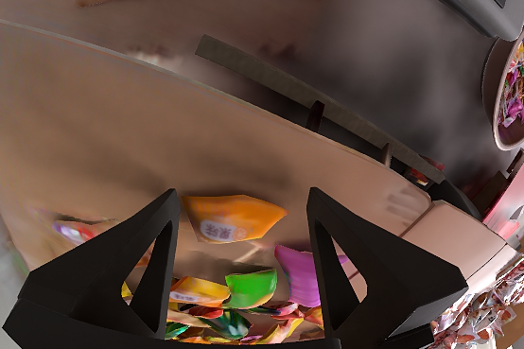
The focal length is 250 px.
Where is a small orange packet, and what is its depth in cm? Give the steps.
Pixel: (229, 225)
Opposite edges: (189, 220), (280, 218)
Size in pixels = √((280 − 189)² + (220 − 218)²) = 91 px
True size ≈ 4.6 cm
Depth = focal length × true size ÷ size in pixels = 250 × 4.6 ÷ 91 = 12.6 cm
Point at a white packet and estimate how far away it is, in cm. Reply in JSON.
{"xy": [470, 317], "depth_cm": 26.4}
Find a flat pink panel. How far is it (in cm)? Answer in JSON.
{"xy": [509, 200], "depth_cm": 61.3}
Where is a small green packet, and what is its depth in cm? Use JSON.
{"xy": [238, 284], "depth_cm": 14.7}
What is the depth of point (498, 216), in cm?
64.6
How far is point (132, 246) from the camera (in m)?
0.06
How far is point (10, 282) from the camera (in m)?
0.36
